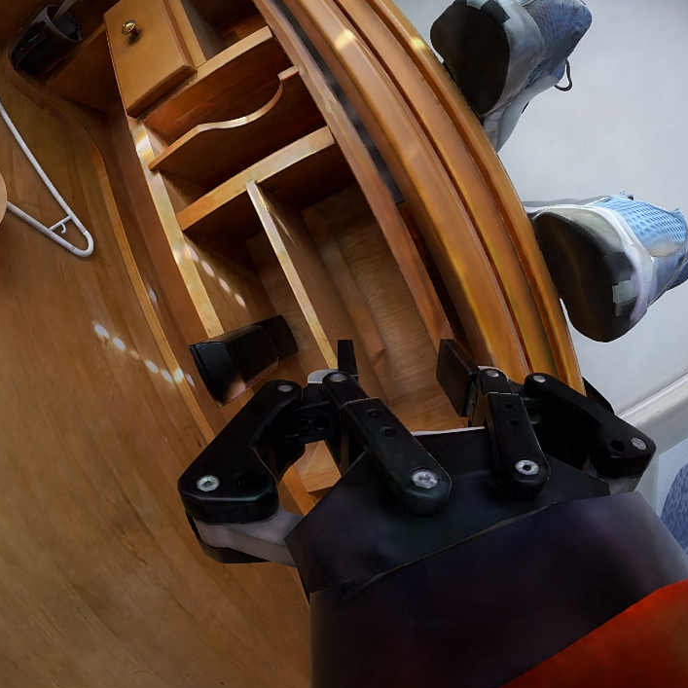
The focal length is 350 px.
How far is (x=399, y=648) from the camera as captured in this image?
3.0 centimetres

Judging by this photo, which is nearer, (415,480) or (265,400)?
(415,480)

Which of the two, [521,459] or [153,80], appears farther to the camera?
[153,80]

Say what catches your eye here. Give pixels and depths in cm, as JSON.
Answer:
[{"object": "black bar", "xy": [237, 352], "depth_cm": 26.2}, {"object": "white hanger", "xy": [23, 145], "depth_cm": 25.3}, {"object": "small drawer", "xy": [138, 54], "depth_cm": 23.7}, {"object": "blue grey sneaker", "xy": [636, 241], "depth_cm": 14.2}, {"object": "black cup", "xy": [60, 55], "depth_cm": 25.2}]

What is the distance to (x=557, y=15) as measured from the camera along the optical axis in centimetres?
11.8

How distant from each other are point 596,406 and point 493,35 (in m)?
0.195

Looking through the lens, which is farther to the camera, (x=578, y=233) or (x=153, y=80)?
(x=153, y=80)

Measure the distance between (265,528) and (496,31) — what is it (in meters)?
0.242

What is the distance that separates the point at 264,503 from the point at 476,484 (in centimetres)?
4.9

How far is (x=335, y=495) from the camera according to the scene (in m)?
0.074

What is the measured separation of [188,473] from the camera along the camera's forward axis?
7.4 cm

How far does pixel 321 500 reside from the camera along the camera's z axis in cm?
7.3

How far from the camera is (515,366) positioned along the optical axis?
0.205m

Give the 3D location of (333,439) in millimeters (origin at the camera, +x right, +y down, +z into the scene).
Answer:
(-4, 34, 125)

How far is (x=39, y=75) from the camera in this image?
10.15 inches

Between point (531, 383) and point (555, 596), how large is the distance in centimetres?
10.2

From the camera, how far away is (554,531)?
0.034 m

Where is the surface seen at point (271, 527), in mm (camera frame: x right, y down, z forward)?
(-16, 41, 71)
